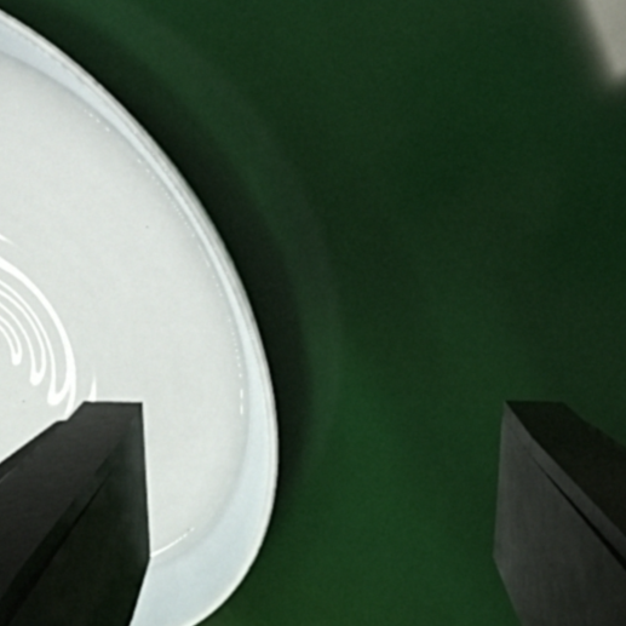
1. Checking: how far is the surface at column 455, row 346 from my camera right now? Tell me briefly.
Close to 0.151 m.
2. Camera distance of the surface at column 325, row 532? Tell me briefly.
Close to 0.183 m.
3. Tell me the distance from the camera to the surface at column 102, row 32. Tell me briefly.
Roughly 0.150 m.
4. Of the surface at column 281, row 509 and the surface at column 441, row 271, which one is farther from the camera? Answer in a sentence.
The surface at column 281, row 509 sits farther back.
